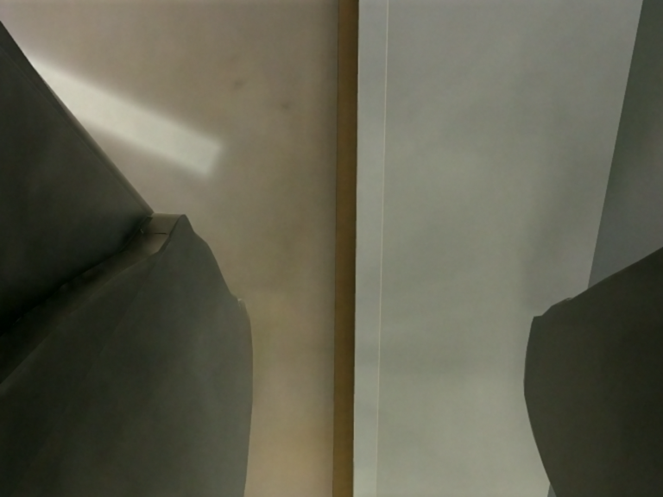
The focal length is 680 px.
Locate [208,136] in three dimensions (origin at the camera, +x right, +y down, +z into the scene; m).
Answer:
(-0.015, -0.014, 0.086)

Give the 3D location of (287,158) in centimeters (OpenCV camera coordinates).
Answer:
(-0.6, -1.2, 8.7)

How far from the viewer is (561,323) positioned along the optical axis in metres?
0.07

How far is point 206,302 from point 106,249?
17 mm

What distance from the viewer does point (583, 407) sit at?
2.55 inches

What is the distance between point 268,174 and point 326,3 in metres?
0.02

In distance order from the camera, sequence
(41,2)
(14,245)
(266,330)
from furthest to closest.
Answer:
(266,330) → (41,2) → (14,245)

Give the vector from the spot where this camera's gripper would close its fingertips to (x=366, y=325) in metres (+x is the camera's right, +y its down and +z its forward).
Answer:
(-0.003, 0.006, 0.015)

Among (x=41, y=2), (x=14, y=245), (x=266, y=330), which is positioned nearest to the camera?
(x=14, y=245)

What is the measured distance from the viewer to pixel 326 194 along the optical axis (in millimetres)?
90

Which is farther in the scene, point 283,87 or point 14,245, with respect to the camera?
point 283,87

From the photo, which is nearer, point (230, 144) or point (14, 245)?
point (14, 245)

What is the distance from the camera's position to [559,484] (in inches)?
2.75

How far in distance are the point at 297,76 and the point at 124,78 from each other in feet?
0.07

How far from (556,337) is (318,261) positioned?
0.116 ft

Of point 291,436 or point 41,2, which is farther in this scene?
point 291,436

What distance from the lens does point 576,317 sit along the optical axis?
0.07 meters

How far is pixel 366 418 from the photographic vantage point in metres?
0.10

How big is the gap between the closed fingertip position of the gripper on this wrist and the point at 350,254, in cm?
1.5

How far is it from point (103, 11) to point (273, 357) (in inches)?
2.06

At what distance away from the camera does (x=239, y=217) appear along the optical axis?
9.1 centimetres

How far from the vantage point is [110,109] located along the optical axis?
8.3 centimetres

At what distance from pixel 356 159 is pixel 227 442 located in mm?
39

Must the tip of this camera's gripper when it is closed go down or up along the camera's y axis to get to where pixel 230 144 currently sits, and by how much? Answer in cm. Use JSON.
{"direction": "up", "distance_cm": 1.8}

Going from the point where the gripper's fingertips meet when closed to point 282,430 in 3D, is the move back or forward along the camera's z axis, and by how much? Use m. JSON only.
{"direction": "forward", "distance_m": 0.030}

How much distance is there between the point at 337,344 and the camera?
0.10 metres

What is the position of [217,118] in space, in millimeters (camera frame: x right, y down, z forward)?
(-14, -16, 85)
